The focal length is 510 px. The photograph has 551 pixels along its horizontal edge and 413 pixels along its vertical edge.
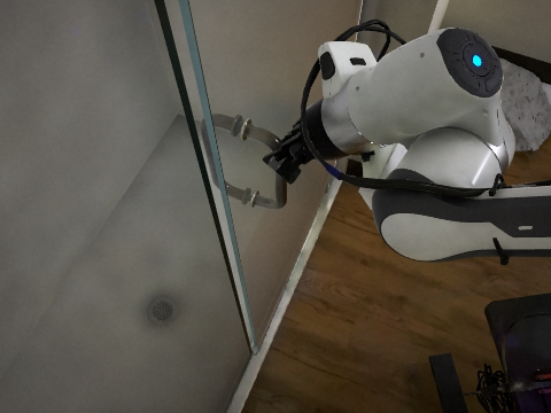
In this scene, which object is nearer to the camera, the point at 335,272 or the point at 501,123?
the point at 501,123

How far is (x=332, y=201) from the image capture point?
76.31 inches

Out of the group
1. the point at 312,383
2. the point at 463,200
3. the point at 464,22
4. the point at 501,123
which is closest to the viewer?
the point at 463,200

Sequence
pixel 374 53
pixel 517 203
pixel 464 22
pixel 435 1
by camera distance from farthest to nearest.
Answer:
pixel 464 22
pixel 374 53
pixel 435 1
pixel 517 203

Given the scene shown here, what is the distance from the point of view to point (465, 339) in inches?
66.65

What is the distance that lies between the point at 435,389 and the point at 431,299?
0.982 feet

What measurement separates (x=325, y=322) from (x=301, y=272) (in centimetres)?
19.7

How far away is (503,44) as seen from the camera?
214.5 centimetres

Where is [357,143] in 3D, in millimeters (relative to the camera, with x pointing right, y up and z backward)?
(89, 68, -547)

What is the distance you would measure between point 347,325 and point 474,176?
133.6 centimetres

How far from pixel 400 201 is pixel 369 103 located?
11.2 centimetres

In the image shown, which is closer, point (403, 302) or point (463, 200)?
point (463, 200)

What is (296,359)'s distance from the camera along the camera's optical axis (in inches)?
65.81

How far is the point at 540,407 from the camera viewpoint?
89.6 cm

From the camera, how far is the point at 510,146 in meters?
0.498

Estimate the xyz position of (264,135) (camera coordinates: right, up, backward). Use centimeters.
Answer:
(-1.4, 9.6, -69.3)

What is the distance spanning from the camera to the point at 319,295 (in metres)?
1.774

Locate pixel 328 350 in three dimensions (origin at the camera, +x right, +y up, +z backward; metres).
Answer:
(0.179, -0.480, -1.684)

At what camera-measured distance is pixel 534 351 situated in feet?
3.088

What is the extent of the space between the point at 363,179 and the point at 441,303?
1422 millimetres

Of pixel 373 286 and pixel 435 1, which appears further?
pixel 373 286

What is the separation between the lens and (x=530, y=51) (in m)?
2.117

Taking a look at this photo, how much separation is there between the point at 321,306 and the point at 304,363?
200 millimetres
